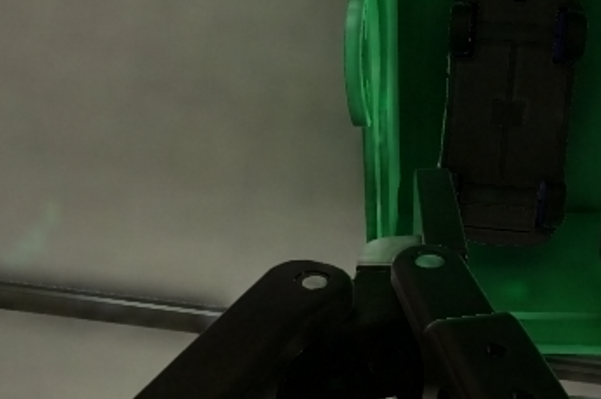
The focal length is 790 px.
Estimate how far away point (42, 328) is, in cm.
28.3
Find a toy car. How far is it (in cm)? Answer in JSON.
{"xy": [537, 40], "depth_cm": 19.4}
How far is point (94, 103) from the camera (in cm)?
24.1
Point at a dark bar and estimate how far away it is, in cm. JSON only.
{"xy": [132, 311], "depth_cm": 26.2}
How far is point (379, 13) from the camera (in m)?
0.176
